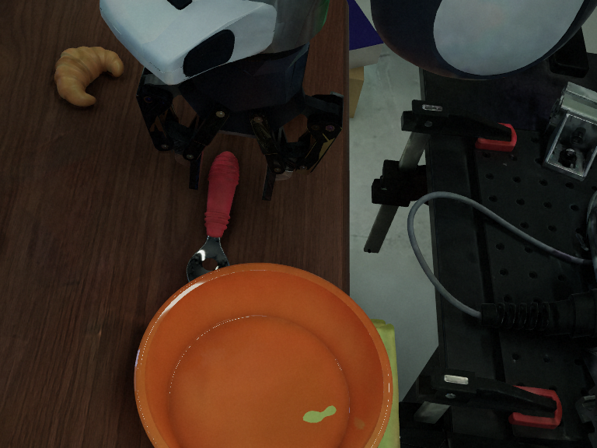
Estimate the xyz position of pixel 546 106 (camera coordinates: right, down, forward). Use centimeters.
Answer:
(25.1, -11.9, 78.4)

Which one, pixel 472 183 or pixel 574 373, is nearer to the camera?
pixel 574 373

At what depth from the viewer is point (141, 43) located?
15.72 inches

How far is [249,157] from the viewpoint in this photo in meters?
0.645

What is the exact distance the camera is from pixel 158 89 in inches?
20.25

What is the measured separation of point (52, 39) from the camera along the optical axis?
2.256ft

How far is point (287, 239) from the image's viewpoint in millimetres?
605

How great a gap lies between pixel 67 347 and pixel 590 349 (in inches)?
15.46

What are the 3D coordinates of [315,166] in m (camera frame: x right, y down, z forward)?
(0.012, -0.042, 0.557)

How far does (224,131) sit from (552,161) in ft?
1.101

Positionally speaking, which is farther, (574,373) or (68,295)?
(574,373)

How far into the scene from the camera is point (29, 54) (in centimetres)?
67.3

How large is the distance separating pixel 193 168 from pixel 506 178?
0.296 meters

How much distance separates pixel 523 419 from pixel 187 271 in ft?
0.873

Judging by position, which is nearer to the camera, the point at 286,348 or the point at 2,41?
the point at 286,348

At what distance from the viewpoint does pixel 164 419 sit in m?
0.492

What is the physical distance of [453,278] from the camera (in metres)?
0.648
